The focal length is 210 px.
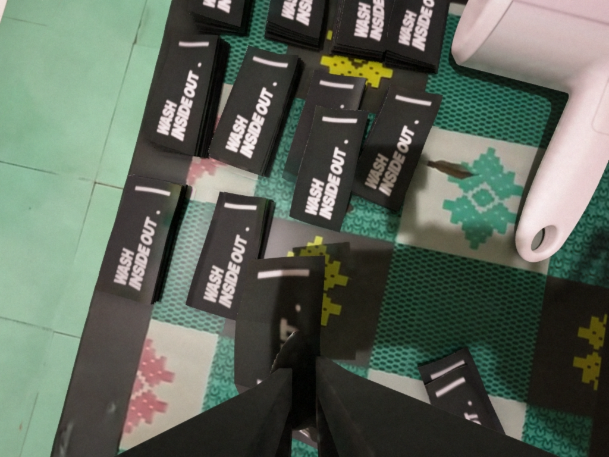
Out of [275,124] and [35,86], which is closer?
[275,124]

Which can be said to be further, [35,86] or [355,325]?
[35,86]

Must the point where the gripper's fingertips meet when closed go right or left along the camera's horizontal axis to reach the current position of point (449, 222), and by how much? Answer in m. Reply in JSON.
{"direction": "right", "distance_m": 0.111}

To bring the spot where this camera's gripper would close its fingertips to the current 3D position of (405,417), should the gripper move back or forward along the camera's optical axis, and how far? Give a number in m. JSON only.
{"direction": "back", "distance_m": 0.054}

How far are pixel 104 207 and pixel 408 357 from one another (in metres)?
0.56

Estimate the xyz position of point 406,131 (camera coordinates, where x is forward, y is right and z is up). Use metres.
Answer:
(0.151, 0.074, 0.070)

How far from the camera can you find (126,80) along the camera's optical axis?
0.43 metres

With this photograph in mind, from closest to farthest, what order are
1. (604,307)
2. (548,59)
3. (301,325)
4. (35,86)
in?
(301,325) → (548,59) → (604,307) → (35,86)

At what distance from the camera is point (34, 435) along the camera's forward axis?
39.6 centimetres

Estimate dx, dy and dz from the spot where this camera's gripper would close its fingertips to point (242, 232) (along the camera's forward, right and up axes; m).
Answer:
(0.069, -0.045, 0.055)

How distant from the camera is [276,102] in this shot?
15.4cm

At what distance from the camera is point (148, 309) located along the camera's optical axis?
0.16m

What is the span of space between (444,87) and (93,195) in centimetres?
59.7

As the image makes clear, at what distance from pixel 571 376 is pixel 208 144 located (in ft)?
1.05

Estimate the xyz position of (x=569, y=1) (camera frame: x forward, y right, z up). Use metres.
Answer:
(0.114, 0.146, 0.125)

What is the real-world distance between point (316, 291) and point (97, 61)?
67.4 cm

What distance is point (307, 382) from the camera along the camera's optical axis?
75 mm

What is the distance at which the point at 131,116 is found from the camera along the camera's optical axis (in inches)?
16.81

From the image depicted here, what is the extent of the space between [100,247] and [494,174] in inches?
24.17

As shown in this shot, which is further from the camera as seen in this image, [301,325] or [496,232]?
[496,232]

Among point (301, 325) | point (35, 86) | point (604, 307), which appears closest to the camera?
point (301, 325)

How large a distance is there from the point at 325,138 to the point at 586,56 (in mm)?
165

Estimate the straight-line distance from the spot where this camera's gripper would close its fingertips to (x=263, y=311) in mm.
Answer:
29

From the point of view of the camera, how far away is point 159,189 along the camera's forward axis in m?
0.15

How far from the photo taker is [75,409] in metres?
0.15

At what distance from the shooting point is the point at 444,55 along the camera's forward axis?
165 millimetres

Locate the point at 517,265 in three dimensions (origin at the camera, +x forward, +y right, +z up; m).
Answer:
(0.156, 0.160, -0.028)
